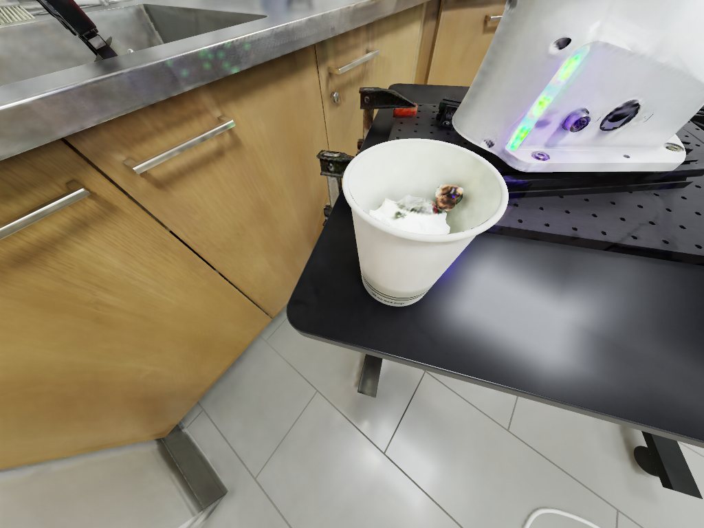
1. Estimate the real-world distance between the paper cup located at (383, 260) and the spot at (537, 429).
Taking depth into account, the paper cup located at (383, 260) and the spot at (537, 429) are 1020mm apart.
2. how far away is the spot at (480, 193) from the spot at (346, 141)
The estimated distance from the spot at (480, 193) to the spot at (346, 141) is 664mm.
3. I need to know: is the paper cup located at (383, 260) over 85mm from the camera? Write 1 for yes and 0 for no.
1
